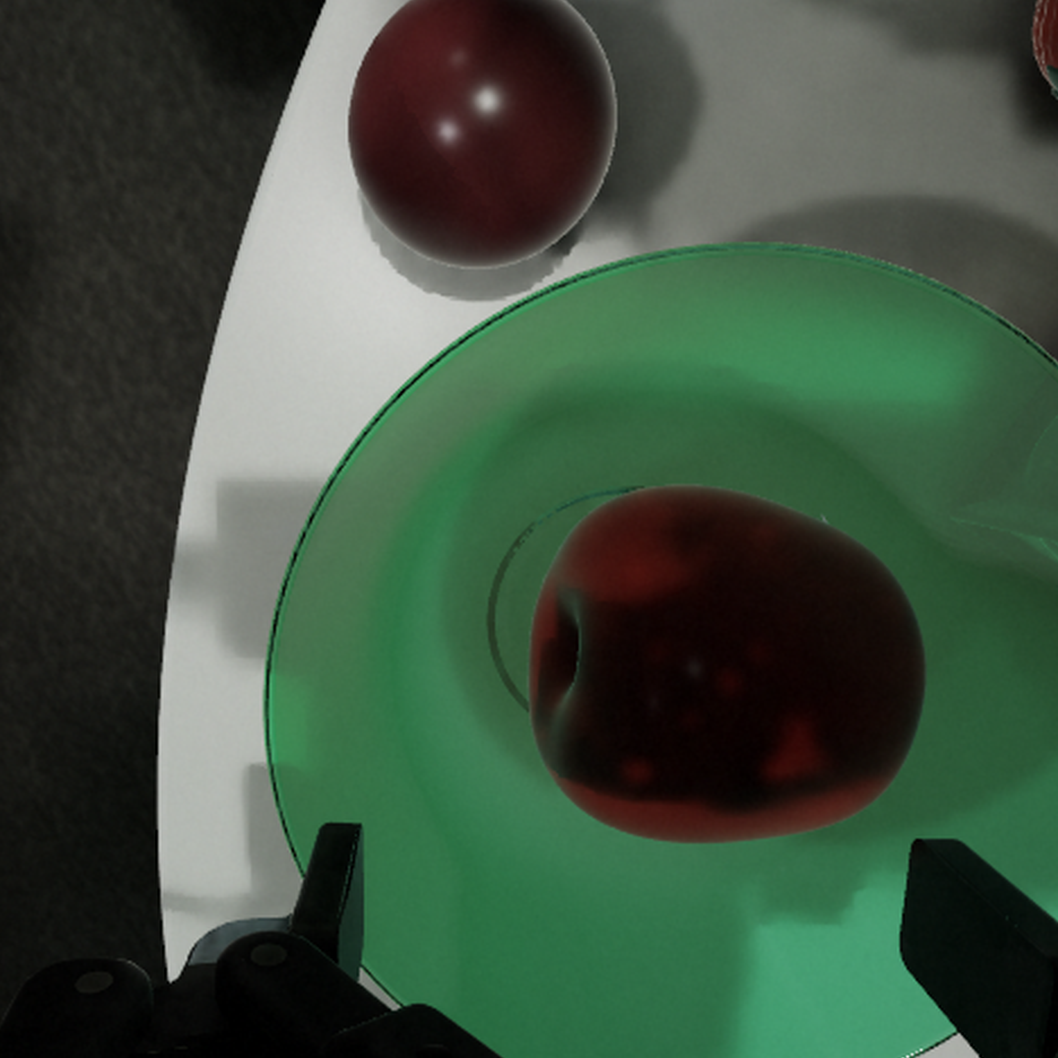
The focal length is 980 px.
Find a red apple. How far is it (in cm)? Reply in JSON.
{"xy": [753, 625], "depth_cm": 17.1}
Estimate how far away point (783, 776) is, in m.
0.177
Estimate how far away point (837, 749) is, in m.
0.178
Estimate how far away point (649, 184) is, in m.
0.222
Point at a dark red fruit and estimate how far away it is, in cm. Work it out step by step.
Location: (493, 62)
Edge pixels: (348, 120), (616, 120)
Size in the image = 616 − 348 = 268 px
Actual size ≈ 5.1 cm
Distance = focal length × actual size ÷ size in the image = 980 × 5.1 ÷ 268 = 18.6 cm
